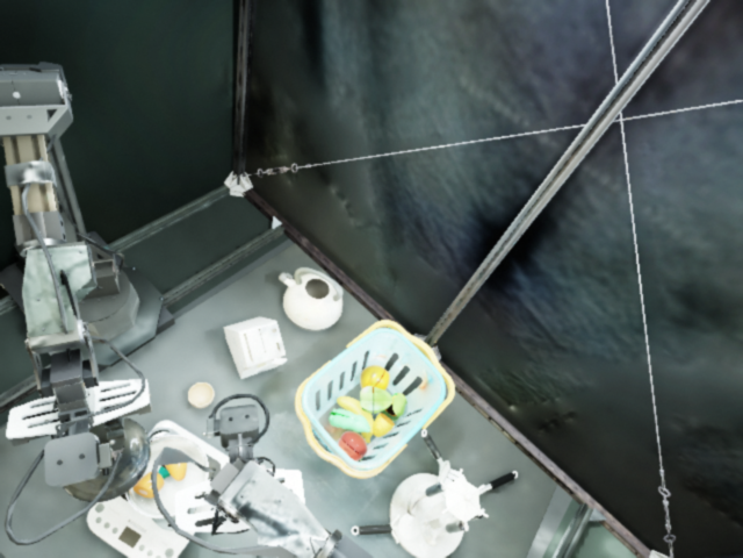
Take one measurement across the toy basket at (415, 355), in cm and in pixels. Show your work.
Actual span: about 18.7 cm
Edges: (333, 359), (410, 439)
Apparent span = sqrt((410 - 333)^2 + (439 - 359)^2) = 111 px
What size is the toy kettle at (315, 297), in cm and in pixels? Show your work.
Actual span: about 12.9 cm
Edges: (283, 303), (342, 294)
Apparent span = sqrt((342 - 283)^2 + (303 - 294)^2) = 60 px
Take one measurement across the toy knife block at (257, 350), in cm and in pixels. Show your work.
Actual span: about 10.4 cm
Edges: (247, 319), (264, 370)
Apparent span = sqrt((264 - 247)^2 + (370 - 319)^2) = 54 px
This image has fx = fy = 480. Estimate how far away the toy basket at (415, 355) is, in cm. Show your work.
Distance from the camera = focal length * actual span / apparent span = 480 * 18.7 / 111 = 80.9 cm
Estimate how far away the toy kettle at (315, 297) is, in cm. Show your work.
Distance from the camera = focal length * actual span / apparent span = 480 * 12.9 / 60 = 103.2 cm
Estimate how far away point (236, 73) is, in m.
0.931
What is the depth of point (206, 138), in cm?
98.2
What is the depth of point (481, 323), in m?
0.883
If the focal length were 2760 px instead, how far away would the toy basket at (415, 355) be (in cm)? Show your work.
Distance from the camera = focal length * actual span / apparent span = 2760 * 18.7 / 111 = 465.0 cm
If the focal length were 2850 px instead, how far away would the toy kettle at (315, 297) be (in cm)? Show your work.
Distance from the camera = focal length * actual span / apparent span = 2850 * 12.9 / 60 = 612.8 cm
